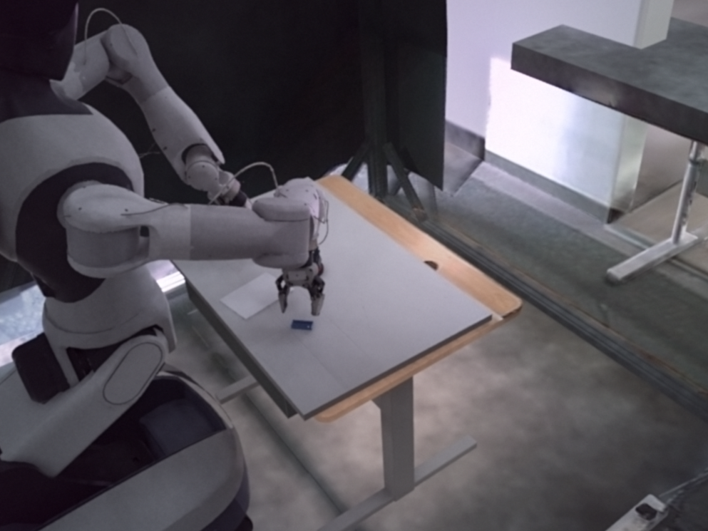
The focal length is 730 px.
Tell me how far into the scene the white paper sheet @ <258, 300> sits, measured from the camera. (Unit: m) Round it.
1.7
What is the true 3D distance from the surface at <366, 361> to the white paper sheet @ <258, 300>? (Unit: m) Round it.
0.3
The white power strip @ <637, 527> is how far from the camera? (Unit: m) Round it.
1.8
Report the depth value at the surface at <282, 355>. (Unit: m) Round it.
1.6
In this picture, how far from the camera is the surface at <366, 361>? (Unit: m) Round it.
1.6
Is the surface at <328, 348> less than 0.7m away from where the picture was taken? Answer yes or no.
no
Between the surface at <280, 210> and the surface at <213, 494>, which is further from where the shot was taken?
surface at <213, 494>
